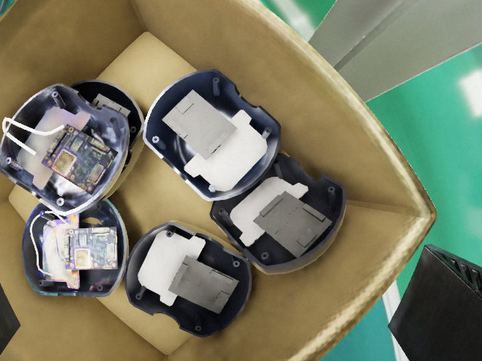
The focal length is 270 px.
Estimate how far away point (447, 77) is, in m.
0.260
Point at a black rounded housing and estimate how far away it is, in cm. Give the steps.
Location: (171, 274)
Edge pixels: (132, 250), (245, 306)
Size in the image = sqrt((245 - 132)^2 + (306 - 250)^2) = 126 px
Actual size ≈ 11.2 cm
Distance = focal length * actual size / size in the image = 270 * 11.2 / 126 = 24.0 cm
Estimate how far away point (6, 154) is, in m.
0.171
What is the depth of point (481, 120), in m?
0.265
